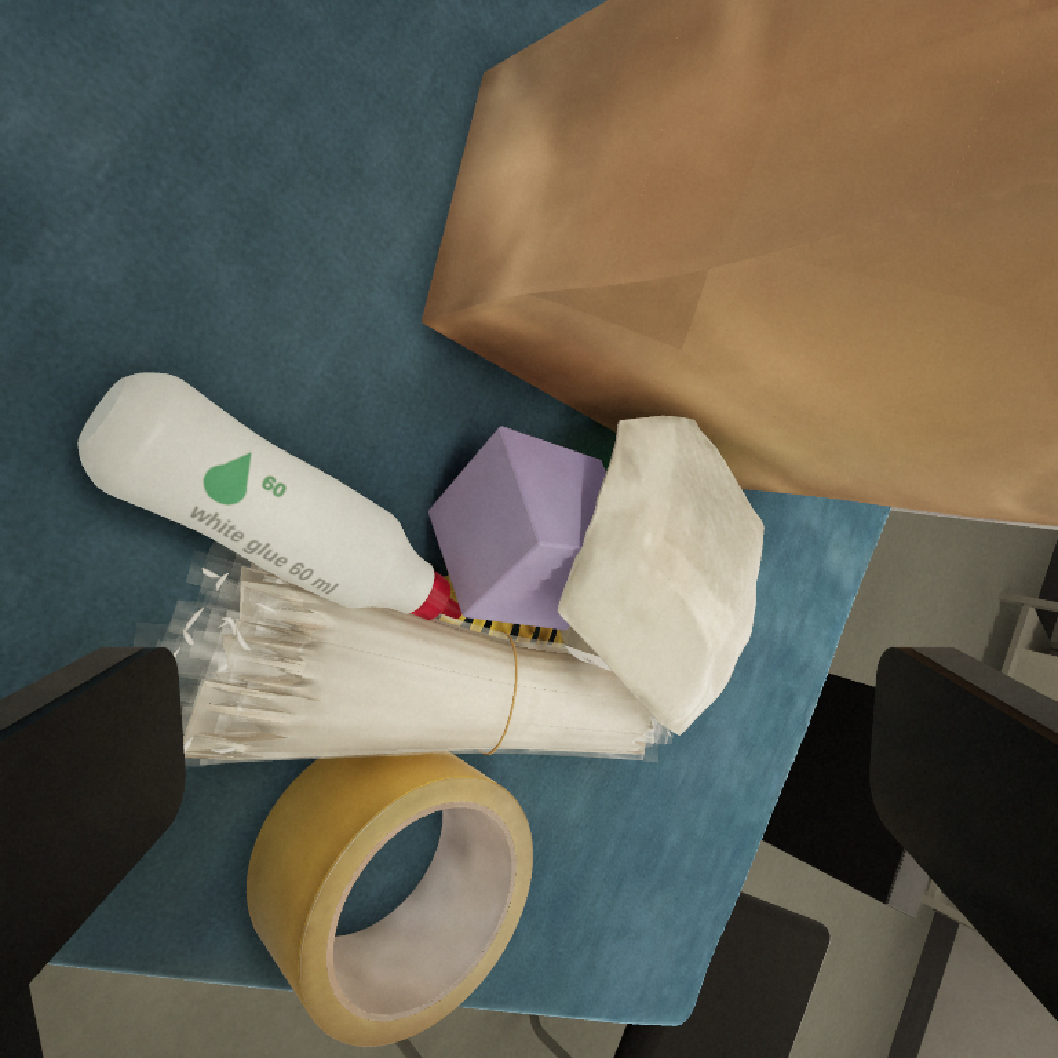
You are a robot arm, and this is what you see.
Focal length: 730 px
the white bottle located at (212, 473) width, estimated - 3.4 centimeters.
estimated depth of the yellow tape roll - 24.7 centimeters.
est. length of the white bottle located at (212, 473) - 11.8 centimeters.
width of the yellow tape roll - 10.7 centimeters.
